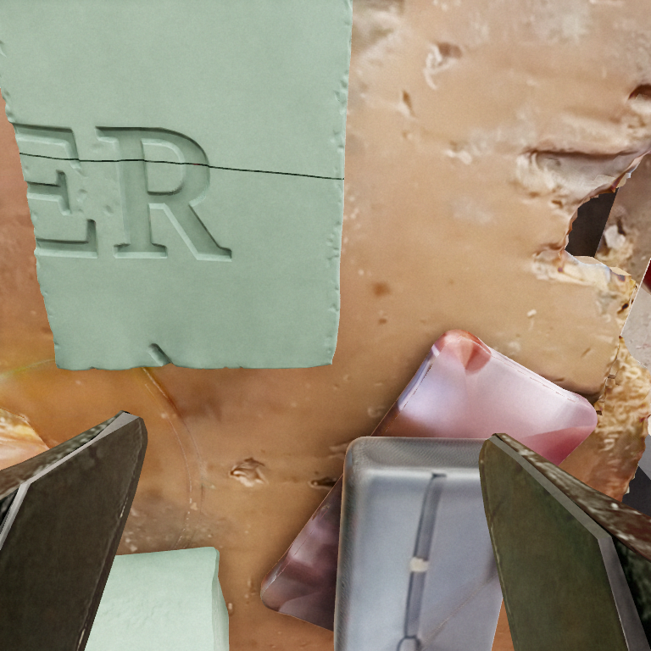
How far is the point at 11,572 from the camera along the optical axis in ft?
0.28

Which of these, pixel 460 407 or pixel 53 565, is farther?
pixel 460 407

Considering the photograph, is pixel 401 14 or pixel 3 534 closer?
pixel 3 534

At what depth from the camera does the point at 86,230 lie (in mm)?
142

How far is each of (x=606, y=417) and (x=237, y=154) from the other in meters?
0.22

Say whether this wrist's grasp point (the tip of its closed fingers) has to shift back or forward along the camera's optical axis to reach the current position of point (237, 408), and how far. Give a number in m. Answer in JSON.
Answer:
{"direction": "forward", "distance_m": 0.113}

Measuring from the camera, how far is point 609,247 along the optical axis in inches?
9.75

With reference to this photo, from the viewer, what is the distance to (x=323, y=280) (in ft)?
0.49

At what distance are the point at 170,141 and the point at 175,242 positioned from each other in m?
0.02

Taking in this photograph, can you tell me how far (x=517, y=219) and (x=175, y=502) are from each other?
19.9 centimetres

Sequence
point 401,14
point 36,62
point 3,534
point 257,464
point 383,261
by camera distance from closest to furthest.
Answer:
1. point 3,534
2. point 36,62
3. point 401,14
4. point 383,261
5. point 257,464

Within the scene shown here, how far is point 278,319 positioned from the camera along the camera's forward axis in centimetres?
15.2

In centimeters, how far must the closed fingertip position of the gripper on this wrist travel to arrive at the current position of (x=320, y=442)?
12.6

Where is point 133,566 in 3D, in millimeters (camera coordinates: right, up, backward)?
(-93, -116, -275)

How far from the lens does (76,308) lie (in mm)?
149

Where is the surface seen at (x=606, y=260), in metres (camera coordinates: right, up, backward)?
(0.123, 0.028, -0.250)

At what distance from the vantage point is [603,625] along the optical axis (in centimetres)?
8.3

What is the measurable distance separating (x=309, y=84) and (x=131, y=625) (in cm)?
23.2

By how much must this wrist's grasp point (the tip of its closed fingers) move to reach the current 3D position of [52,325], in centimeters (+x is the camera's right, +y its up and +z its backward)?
(-6.9, 2.3, -1.1)

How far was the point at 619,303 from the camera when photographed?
241mm

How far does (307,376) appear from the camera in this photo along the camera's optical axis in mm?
248

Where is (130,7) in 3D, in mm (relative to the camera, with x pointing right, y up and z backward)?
(-42, 68, -122)

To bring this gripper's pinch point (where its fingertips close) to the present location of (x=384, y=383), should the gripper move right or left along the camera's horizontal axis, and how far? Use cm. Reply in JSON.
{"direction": "right", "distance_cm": 2.9}

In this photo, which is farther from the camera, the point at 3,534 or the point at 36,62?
the point at 36,62

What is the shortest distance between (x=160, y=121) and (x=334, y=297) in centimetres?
6.0

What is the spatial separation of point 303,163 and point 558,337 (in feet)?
0.52

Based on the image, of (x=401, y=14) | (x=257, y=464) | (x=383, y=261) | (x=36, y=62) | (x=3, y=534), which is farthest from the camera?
(x=257, y=464)
